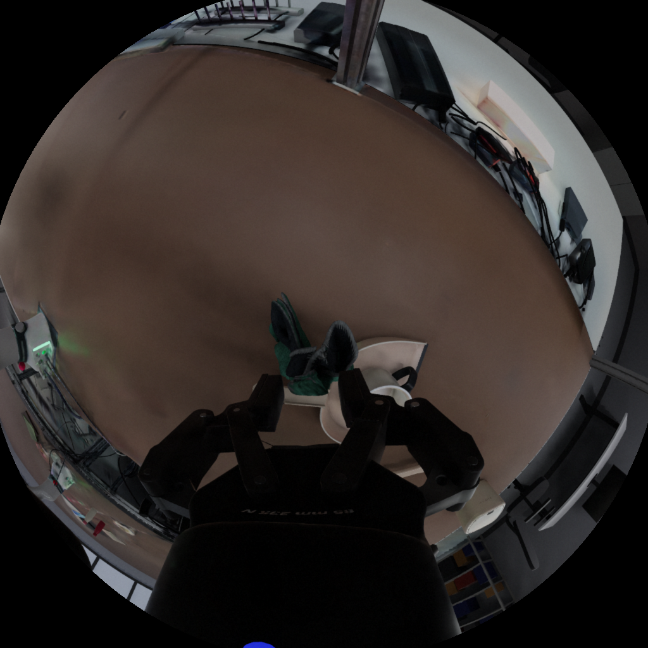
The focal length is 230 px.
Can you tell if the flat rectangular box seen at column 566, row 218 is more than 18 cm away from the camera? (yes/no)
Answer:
yes
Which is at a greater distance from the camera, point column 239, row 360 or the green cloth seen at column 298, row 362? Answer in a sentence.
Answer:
Point column 239, row 360 lies farther out.
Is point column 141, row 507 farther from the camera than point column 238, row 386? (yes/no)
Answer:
yes
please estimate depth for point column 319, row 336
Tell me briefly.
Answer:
39.6 cm, roughly.
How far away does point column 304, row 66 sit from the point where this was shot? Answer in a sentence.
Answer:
That's 27.5 cm.
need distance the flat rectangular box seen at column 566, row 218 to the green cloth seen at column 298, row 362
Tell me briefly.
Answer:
77.5 cm or so.
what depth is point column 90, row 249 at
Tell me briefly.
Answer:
About 33.7 cm.
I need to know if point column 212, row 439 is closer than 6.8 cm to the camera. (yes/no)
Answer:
no
